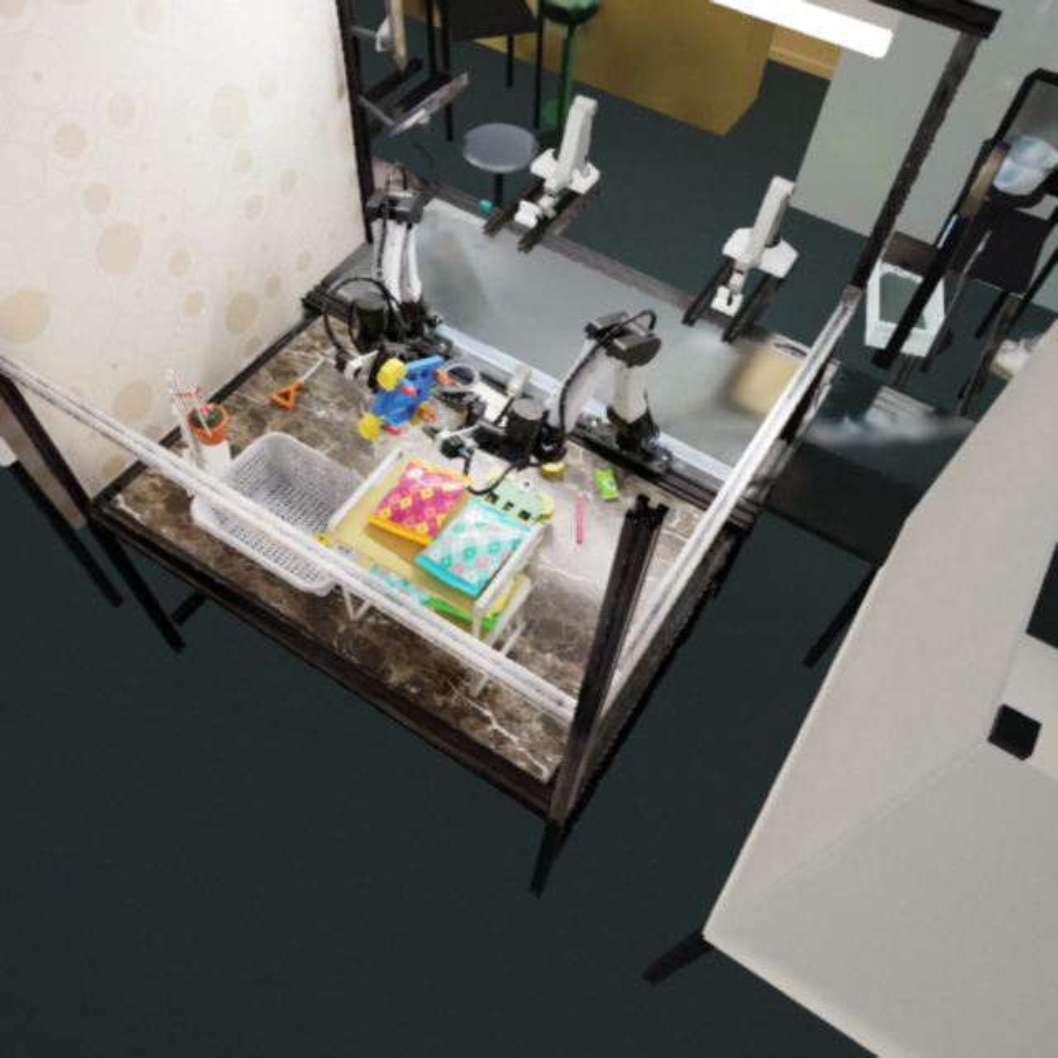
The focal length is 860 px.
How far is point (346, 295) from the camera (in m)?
2.21
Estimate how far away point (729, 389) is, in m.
2.09
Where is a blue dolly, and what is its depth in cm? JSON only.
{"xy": [392, 397], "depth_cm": 160.4}
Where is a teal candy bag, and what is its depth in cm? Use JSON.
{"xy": [450, 556], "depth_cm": 137.6}
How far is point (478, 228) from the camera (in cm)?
237.7
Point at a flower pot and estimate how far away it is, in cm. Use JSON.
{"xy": [215, 419], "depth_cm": 176.1}
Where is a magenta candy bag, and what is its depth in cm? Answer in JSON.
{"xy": [424, 508], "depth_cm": 142.5}
